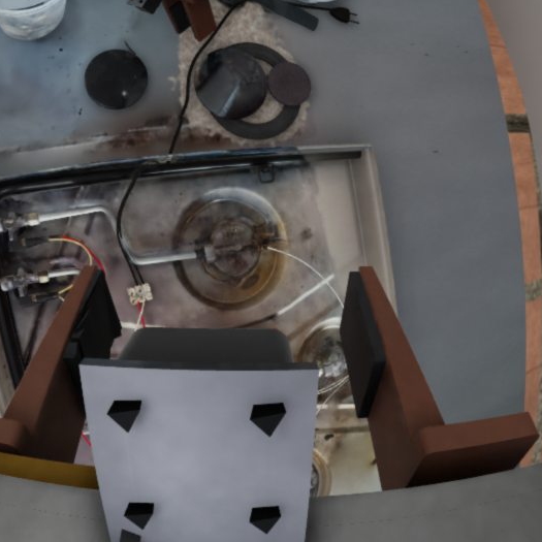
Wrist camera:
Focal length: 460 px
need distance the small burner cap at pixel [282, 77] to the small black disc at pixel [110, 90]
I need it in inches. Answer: About 8.1 inches.
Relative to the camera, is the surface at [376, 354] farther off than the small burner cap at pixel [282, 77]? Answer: Nope.
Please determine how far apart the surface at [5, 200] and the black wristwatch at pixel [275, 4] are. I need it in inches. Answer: About 16.0 inches.
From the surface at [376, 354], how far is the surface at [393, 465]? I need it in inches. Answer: About 1.1 inches.
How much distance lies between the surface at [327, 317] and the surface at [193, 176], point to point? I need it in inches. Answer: About 9.2 inches.
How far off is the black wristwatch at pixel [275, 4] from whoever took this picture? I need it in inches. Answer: About 20.6 inches.
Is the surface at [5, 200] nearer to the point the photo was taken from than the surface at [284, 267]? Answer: Yep.
